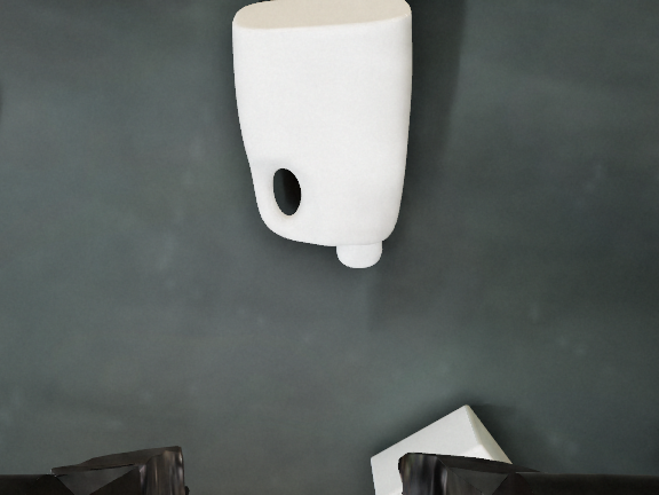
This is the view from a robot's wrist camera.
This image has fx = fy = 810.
**Question:** Camera-to-white toy detergent jug located at <307, 62> range?
**Answer:** around 178 millimeters

**Question:** From this vantage point, how far off is the spot at <482, 298>?
**Answer:** around 240 millimeters

**Question:** What's the depth to the spot at <511, 171>?
**Answer:** around 223 millimeters

**Question:** How far away does the spot at <179, 5> sit from the point where this was shot?
**Answer:** around 200 millimeters

**Question:** How far does the camera sit from the spot at <230, 12>?
**Answer:** around 201 millimeters

